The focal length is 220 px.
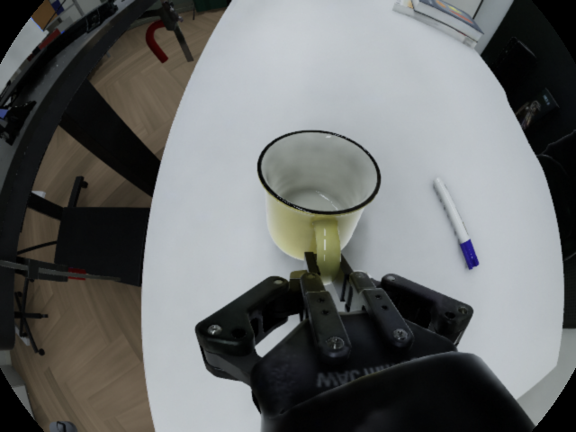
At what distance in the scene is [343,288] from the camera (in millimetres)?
135

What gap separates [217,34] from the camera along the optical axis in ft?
1.271

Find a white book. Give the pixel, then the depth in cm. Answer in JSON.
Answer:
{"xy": [400, 4], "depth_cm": 40.9}

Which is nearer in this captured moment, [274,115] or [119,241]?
[274,115]

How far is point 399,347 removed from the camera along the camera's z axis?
63 millimetres

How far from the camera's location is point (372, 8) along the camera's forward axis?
43.7 cm

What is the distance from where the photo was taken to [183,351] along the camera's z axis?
212 mm

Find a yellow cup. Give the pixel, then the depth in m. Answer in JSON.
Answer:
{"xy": [321, 196], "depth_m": 0.248}

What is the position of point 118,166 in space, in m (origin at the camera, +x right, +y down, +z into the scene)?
(-0.330, -0.097, 0.343)

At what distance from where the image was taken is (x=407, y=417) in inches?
0.92

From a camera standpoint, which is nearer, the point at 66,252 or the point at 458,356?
the point at 458,356

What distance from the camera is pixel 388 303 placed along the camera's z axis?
88 mm

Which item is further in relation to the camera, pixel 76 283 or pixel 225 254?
pixel 76 283

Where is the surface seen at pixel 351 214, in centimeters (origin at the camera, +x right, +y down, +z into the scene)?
(4.5, -0.1, 15.5)

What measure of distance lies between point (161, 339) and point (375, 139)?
15.18 inches

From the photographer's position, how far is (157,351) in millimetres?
211

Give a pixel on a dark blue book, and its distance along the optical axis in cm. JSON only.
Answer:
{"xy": [433, 8], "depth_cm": 35.9}

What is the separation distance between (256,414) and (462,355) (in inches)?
10.40

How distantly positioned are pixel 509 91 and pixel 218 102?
1.126m

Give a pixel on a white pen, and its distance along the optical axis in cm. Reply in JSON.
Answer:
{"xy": [437, 183], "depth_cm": 25.1}

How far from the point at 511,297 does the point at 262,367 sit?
398 millimetres
